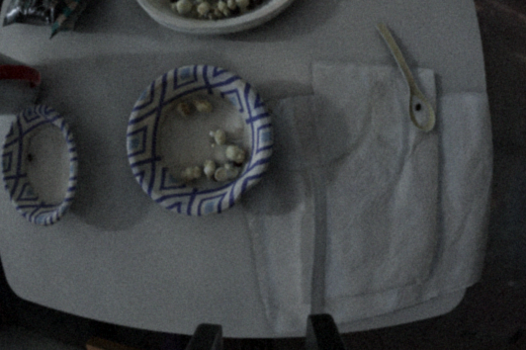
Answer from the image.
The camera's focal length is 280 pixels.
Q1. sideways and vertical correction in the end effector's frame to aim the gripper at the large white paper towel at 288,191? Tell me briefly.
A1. It's 2.6cm to the right and 3.6cm up.

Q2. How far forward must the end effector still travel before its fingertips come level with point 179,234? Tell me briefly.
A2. Roughly 24.0cm.

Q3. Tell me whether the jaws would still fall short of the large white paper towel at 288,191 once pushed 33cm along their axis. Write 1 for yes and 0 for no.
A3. 0

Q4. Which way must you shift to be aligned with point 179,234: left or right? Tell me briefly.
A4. Left, I think.

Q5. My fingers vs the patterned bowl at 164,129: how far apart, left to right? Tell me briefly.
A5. Just about 11.0cm to the left.

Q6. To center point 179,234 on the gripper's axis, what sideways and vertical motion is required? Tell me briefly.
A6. Move 9.8cm to the left and 1.6cm down.

